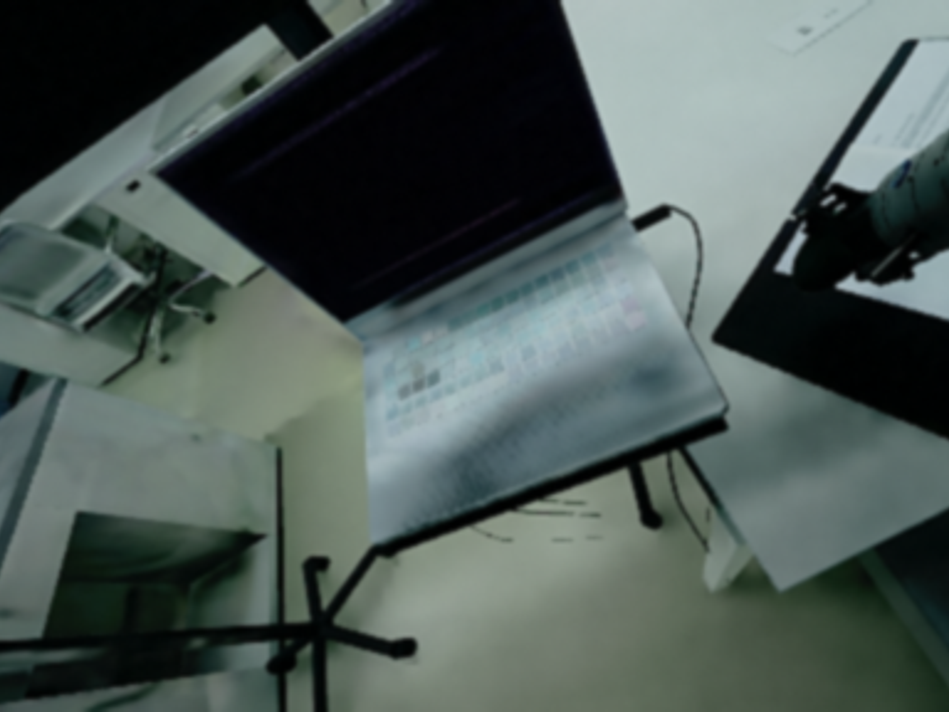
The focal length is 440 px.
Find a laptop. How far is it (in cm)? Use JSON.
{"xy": [438, 223], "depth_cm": 42.9}
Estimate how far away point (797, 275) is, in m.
0.40
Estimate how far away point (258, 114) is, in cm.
33.3
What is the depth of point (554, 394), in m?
0.40
